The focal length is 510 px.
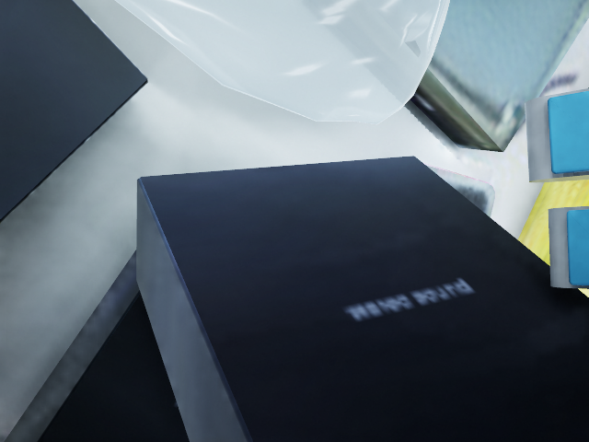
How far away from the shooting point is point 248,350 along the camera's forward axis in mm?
124

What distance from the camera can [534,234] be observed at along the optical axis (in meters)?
0.357

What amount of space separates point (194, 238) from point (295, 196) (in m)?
0.045

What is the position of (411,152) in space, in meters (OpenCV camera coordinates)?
(0.074, -0.043, 0.325)

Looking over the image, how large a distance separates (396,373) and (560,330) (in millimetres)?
58

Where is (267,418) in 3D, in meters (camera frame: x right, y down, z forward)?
(-0.006, 0.042, 0.110)

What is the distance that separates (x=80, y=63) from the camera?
0.192 meters

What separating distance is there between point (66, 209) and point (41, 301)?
0.147 ft

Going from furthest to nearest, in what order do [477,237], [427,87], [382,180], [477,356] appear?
[427,87], [382,180], [477,237], [477,356]

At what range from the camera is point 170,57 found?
10.03 inches

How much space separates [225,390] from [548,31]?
30.7cm

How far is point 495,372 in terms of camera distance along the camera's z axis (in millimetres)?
132

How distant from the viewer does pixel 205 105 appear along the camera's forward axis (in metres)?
0.265

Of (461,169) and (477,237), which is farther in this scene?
(461,169)

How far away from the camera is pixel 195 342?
13.3cm

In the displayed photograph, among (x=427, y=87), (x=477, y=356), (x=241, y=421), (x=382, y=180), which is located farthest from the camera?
(x=427, y=87)

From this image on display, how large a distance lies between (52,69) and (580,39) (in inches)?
14.34

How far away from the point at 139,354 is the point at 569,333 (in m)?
0.159

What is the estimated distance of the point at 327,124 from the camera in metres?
0.297

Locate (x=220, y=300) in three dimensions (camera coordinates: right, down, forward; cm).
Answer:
(-2.0, 2.1, 13.6)

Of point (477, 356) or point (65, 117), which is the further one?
point (65, 117)

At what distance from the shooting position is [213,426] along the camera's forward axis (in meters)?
0.127

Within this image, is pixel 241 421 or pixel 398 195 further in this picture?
pixel 398 195
